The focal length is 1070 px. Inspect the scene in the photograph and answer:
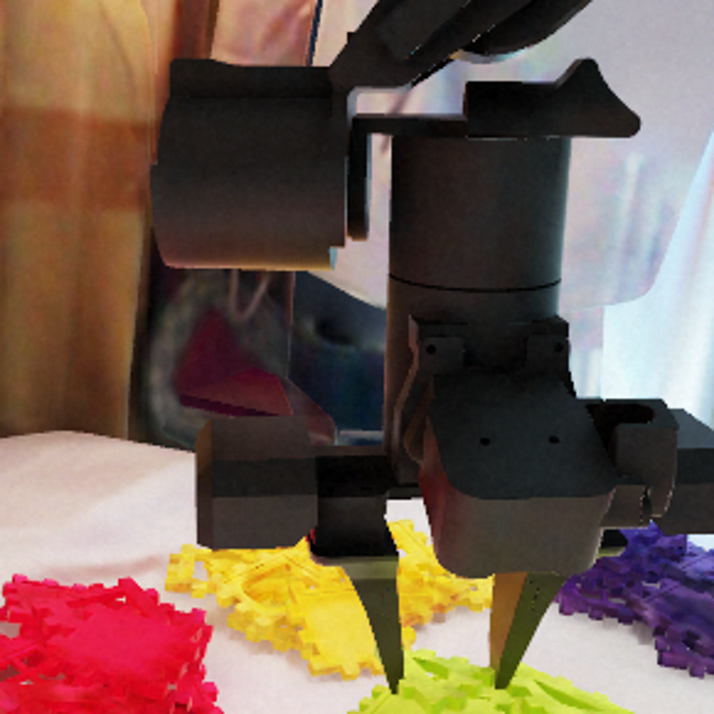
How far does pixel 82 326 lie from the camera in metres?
0.842

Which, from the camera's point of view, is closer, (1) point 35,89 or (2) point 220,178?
(2) point 220,178

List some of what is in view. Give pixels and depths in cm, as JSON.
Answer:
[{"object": "lime green triangle tile", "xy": [427, 690], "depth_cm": 37.5}]

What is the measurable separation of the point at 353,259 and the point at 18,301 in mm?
261

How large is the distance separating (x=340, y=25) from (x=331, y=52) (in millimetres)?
21

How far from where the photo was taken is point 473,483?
291 mm

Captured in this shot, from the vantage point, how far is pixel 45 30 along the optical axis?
2.522 ft

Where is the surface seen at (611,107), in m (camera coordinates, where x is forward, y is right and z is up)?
(0.325, 0.076, 0.074)

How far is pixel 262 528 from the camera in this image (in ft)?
1.112

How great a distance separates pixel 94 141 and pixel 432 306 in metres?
0.557

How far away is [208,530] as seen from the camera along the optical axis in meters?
0.338

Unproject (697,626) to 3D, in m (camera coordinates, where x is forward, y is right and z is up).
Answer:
(0.509, 0.161, -0.127)

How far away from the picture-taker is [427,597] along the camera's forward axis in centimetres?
51.1

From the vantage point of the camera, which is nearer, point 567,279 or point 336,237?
point 336,237

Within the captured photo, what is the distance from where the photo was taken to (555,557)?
303mm

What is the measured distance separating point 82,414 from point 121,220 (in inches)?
6.28

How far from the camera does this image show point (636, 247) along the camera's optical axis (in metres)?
0.779

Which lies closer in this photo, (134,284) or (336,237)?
(336,237)
